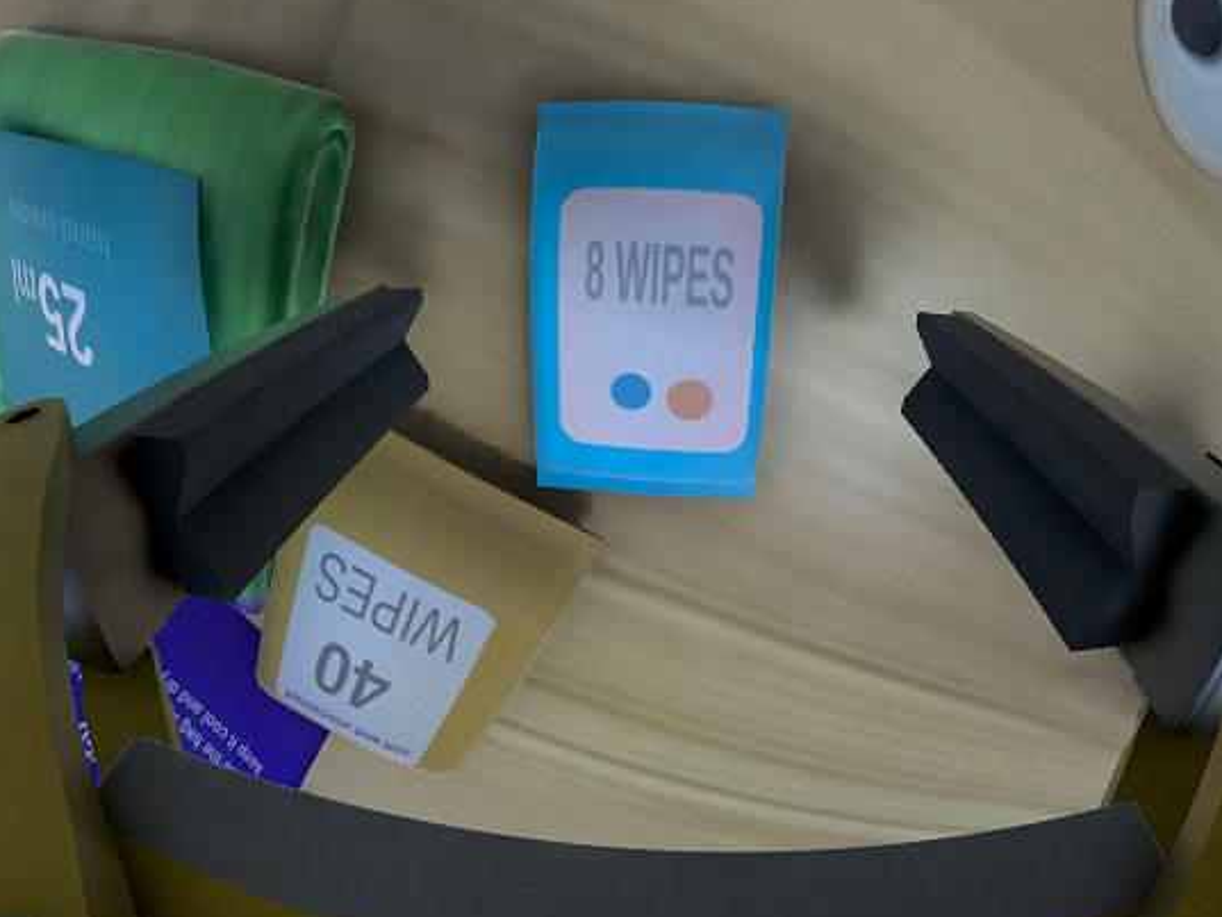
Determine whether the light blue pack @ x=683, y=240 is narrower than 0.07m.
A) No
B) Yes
B
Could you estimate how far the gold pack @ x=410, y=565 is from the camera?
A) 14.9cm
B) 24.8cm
A
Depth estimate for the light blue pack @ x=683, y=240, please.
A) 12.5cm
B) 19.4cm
A
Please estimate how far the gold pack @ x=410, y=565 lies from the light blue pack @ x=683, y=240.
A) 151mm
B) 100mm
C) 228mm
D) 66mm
B
